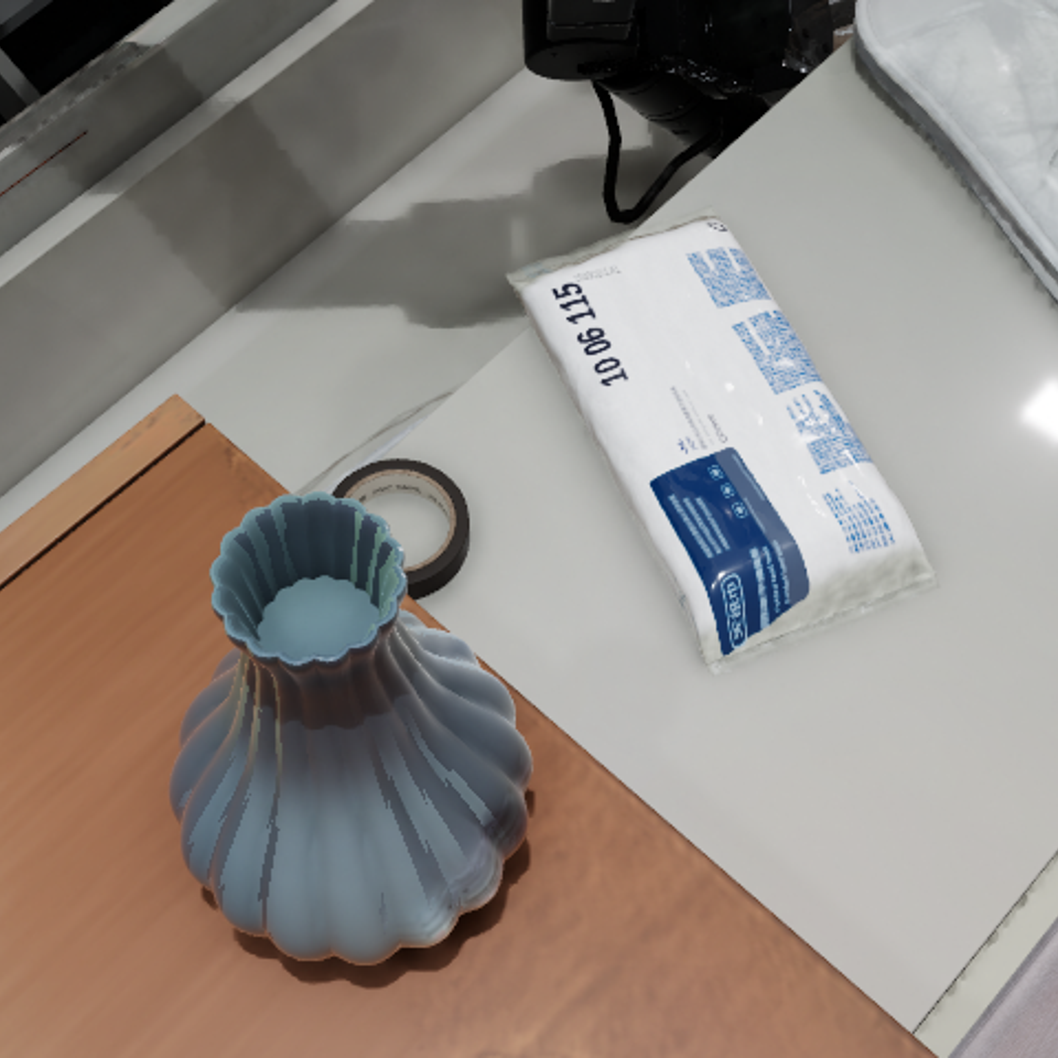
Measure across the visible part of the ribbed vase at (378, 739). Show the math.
Actual size ≈ 9.7 cm
Opposite edges: (191, 703), (533, 769)
Apparent size = √((533 − 191)² + (769 − 703)²) = 348 px
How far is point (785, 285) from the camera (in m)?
0.801
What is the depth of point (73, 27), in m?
1.476
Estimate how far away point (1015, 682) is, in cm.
69.8
